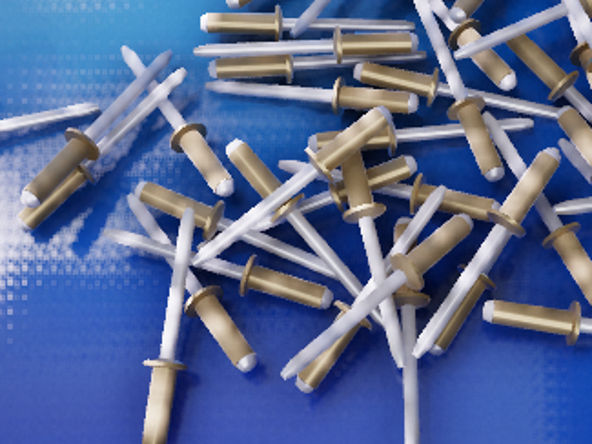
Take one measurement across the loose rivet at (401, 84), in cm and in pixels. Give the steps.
Actual size ≈ 1.7 cm
Edge pixels: (358, 81), (449, 88)
Size in the image = √((449 − 358)² + (88 − 81)²) = 91 px
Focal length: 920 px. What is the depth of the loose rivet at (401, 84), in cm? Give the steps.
Distance = focal length × actual size / size in the image = 920 × 1.7 / 91 = 17.2 cm
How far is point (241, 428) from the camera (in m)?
0.153
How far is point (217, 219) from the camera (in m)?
0.161
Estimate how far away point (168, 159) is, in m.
0.174
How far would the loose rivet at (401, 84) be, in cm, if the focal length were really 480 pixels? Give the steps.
Distance = focal length × actual size / size in the image = 480 × 1.7 / 91 = 9.0 cm
